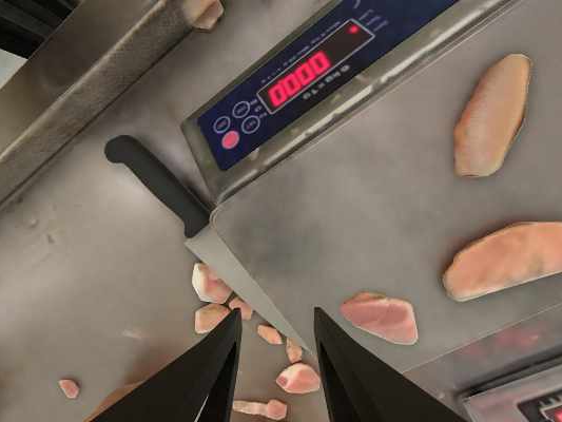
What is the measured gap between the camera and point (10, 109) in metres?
0.16

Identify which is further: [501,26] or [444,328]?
[444,328]

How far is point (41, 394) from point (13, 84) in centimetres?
44.9

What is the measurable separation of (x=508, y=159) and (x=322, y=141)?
10.3cm

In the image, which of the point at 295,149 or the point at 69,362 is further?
the point at 69,362

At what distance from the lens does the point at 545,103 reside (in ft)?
0.38

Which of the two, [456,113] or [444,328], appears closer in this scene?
[456,113]

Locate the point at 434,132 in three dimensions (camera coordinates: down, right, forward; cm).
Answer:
(-4.2, 8.2, 11.7)

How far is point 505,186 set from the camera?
126mm

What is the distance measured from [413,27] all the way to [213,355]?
201 mm

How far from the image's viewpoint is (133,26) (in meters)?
0.15

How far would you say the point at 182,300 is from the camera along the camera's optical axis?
266mm

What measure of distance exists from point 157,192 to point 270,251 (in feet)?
0.49

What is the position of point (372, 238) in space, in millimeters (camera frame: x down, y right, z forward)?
(17, 56, 132)

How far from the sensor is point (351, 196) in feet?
0.41

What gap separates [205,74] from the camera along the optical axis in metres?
0.20

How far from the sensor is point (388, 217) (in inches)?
5.08
